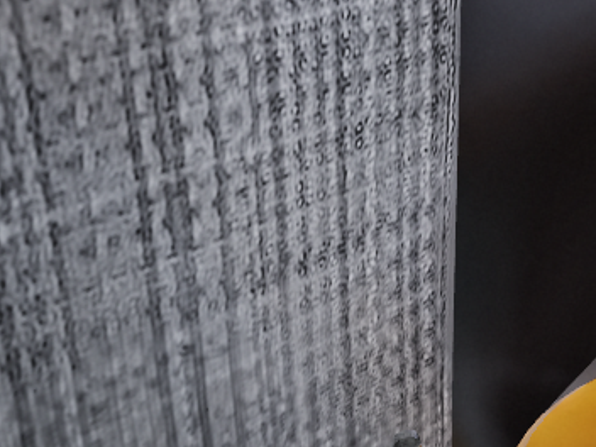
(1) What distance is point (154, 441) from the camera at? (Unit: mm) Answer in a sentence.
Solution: The camera sees point (154, 441) at a depth of 110 millimetres.
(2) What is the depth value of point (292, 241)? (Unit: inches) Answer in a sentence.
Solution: In camera coordinates, point (292, 241) has a depth of 4.4 inches.
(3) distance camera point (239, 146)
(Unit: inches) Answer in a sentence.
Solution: The camera is separated from point (239, 146) by 4.1 inches.
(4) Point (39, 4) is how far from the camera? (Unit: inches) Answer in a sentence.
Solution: From the lens, point (39, 4) is about 3.4 inches away.
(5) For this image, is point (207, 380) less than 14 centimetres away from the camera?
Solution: yes
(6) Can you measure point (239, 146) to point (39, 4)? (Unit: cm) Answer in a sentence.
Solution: The distance separating point (239, 146) and point (39, 4) is roughly 2.5 centimetres.
